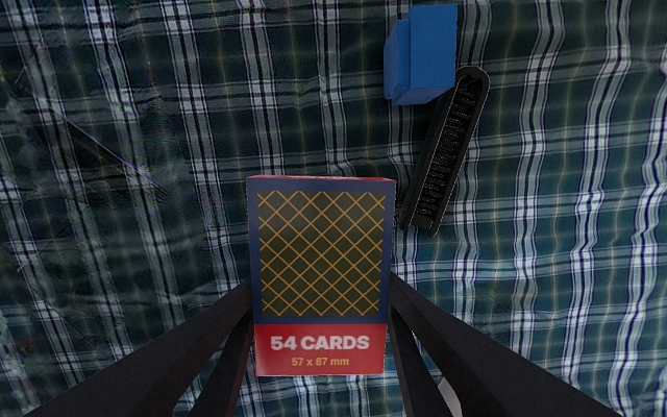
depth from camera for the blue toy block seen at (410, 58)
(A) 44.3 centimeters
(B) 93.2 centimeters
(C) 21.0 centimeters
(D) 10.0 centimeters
D
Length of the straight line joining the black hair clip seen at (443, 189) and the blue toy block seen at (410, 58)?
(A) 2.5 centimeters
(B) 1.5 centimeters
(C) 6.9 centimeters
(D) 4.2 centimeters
C
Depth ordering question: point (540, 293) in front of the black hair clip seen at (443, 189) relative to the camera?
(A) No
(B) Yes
A
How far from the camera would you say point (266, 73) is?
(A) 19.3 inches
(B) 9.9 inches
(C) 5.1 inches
C
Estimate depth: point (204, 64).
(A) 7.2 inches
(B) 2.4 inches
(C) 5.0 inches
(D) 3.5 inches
C
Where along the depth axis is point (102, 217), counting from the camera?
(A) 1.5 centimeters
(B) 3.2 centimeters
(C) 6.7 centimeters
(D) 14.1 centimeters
D
